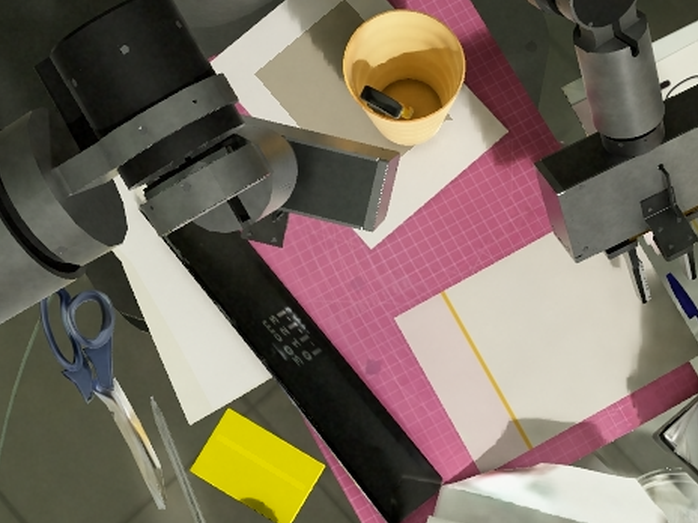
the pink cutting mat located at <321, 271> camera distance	1.33 m
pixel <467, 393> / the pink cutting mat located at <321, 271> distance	0.16 m
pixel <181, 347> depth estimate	1.32 m
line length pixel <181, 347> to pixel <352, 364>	0.14 m
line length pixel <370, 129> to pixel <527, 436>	0.29 m
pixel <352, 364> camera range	1.31 m
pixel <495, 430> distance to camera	1.29 m
